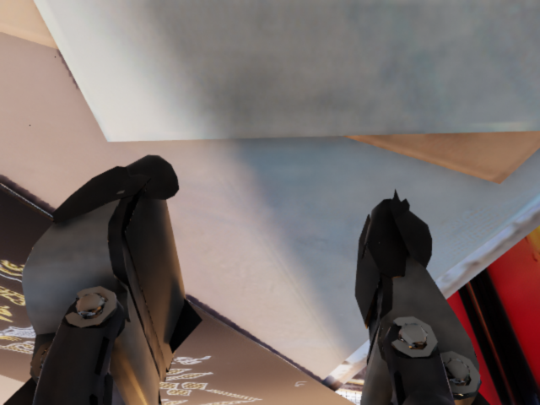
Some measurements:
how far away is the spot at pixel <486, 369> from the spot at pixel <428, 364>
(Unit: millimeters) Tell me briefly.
Roughly 734 millimeters in a straight line.
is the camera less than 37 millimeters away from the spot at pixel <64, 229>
no
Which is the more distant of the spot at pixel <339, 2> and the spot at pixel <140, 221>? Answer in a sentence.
The spot at pixel <339, 2> is the more distant one.
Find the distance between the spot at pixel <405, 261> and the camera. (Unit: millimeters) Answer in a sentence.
I'd estimate 104 millimeters.
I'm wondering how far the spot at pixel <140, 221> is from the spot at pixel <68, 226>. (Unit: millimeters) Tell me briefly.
Roughly 14 millimeters in a straight line.
